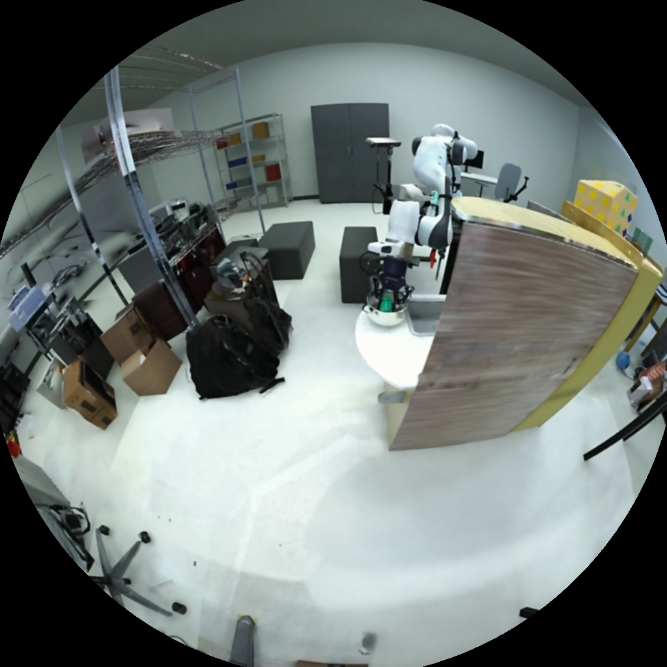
- the spot at pixel 522,289 compared to the spot at pixel 285,547, nearer: the spot at pixel 522,289
- depth reading for the backpack at pixel 217,343: 1029 millimeters
- distant one of the black bag at pixel 277,323, the spot at pixel 270,455: the black bag at pixel 277,323
- the spot at pixel 152,468 observed depth: 879 millimeters
- the spot at pixel 522,289 to the black bag at pixel 277,323 dist: 1103 millimeters
- the spot at pixel 421,353 depth estimate: 635 millimeters
- the spot at pixel 449,524 depth: 683 millimeters
